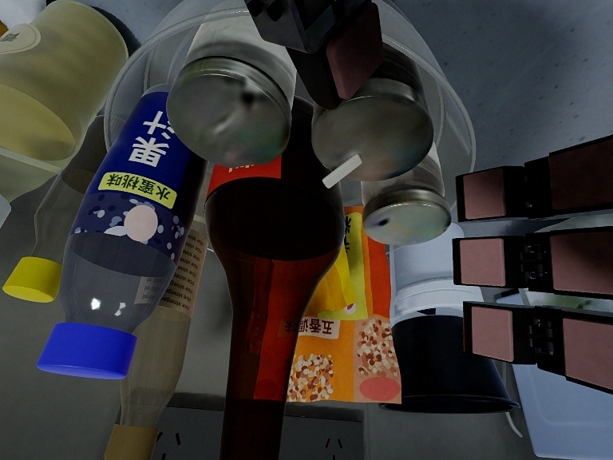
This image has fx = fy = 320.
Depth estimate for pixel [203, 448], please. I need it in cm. 27.1 centimeters.
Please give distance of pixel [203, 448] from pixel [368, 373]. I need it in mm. 156 millimeters.
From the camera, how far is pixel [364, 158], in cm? 19.1 centimeters.
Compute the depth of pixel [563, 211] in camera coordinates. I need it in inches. 5.3 inches.
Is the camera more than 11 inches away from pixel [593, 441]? Yes.
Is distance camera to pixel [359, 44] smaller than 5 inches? Yes.
